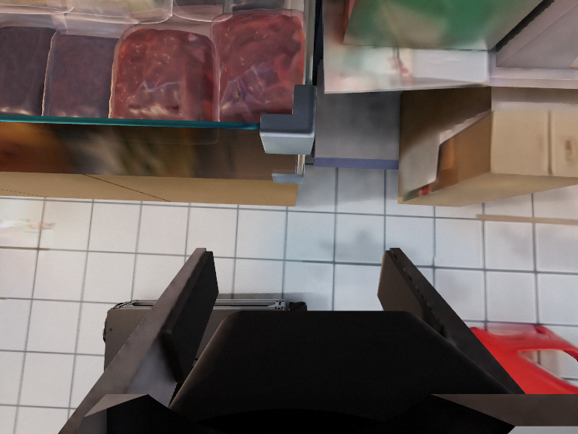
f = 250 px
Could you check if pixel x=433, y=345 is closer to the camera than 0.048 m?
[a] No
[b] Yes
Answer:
b
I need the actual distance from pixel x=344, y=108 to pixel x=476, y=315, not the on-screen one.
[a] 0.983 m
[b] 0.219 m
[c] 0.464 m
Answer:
a
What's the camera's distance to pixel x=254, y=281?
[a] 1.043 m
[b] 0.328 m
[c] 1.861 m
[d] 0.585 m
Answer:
a
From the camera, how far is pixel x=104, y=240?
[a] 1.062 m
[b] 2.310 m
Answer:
a
